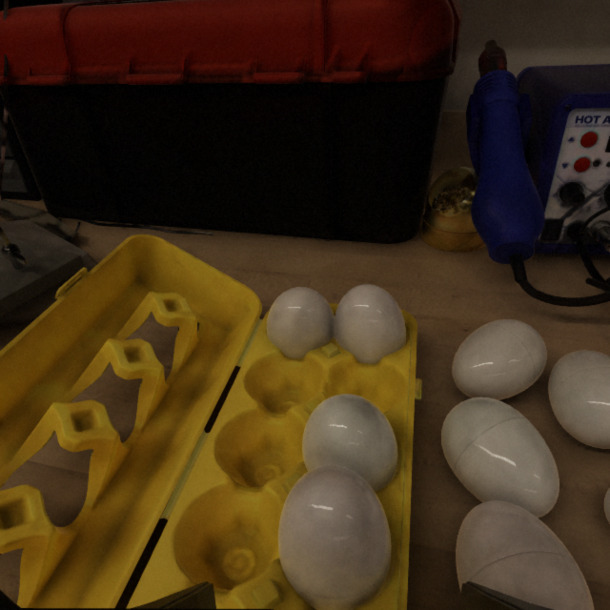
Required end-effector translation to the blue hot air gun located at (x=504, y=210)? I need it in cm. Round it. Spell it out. Right thirteen centimetres; up eight centimetres; forward twenty-five centimetres.
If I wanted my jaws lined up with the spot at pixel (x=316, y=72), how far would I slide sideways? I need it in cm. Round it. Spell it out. Left one centimetre.
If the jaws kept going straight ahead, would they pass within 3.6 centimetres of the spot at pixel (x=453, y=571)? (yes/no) No.
